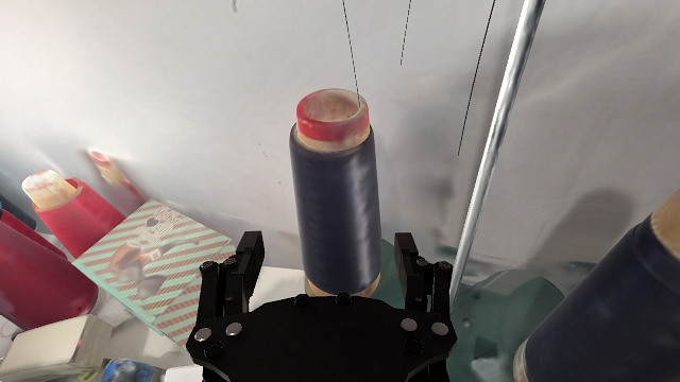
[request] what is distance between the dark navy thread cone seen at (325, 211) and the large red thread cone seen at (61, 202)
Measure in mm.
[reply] ~295mm
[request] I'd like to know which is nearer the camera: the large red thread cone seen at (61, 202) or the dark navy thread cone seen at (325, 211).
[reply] the dark navy thread cone
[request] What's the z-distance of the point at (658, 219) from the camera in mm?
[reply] ~135mm
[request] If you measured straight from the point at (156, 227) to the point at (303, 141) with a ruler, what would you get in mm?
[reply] ~261mm
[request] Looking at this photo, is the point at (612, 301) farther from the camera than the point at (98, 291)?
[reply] no
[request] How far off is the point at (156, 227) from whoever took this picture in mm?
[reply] ~369mm
